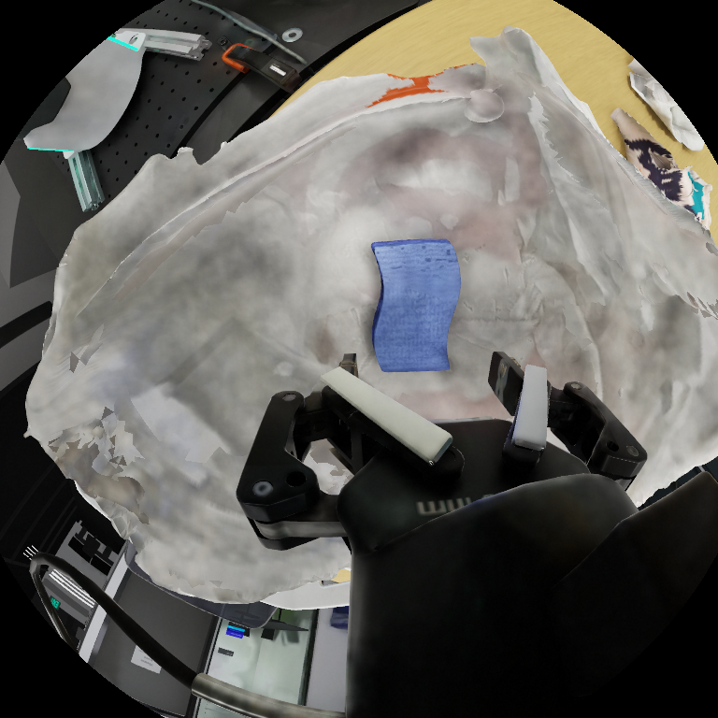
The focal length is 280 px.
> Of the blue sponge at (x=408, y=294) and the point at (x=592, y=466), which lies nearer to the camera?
The point at (x=592, y=466) is closer.
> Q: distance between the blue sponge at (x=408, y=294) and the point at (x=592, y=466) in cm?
About 17.4 cm.
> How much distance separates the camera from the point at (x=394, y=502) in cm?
Looks like 6.6 cm.
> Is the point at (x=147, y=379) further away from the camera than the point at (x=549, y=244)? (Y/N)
N
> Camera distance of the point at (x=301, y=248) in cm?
It's roughly 21.1 cm from the lens.
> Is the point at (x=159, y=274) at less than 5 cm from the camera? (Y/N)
N
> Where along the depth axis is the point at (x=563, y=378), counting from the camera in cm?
It's about 22.2 cm away.
